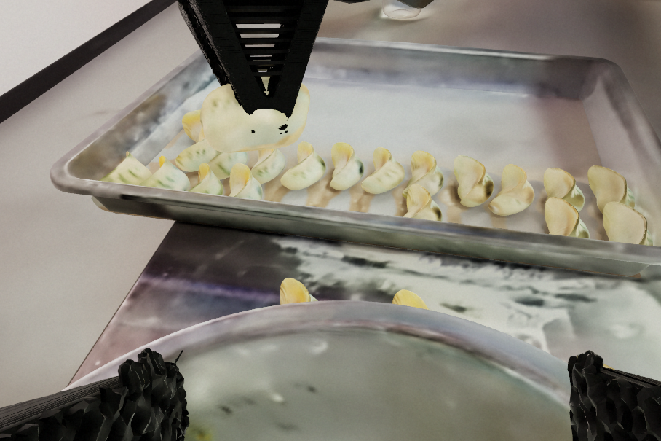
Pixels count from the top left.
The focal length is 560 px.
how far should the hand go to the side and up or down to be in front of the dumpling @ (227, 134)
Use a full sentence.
Depth aside, aligning with the dumpling @ (227, 134) needs a move of 0.061 metres left and 0.027 metres up.
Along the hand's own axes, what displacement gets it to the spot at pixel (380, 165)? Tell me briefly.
Move 0.015 metres right, 0.029 metres down and 0.400 metres forward.
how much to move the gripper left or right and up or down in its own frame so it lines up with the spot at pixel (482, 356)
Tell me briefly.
The gripper should go 0.050 metres right and 0.065 metres down.
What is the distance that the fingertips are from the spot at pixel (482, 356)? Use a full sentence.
The gap from the gripper tips to the spot at pixel (482, 356) is around 0.155 metres.
